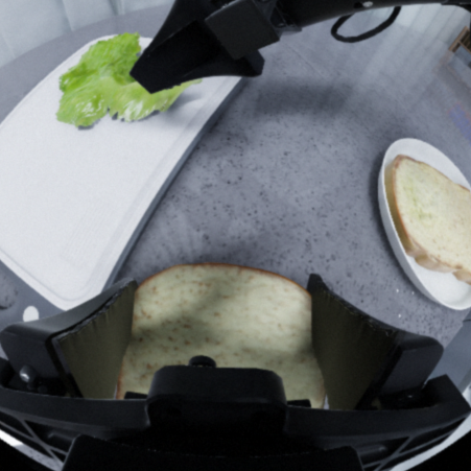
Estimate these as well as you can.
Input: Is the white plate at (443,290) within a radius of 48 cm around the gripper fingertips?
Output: yes
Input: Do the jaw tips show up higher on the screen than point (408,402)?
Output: yes
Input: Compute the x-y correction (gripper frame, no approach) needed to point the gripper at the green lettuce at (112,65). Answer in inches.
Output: 4.5 in to the left and 6.9 in up
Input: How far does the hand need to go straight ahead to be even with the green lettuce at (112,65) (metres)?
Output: 0.129 m
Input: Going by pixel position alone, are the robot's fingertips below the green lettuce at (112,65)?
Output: yes
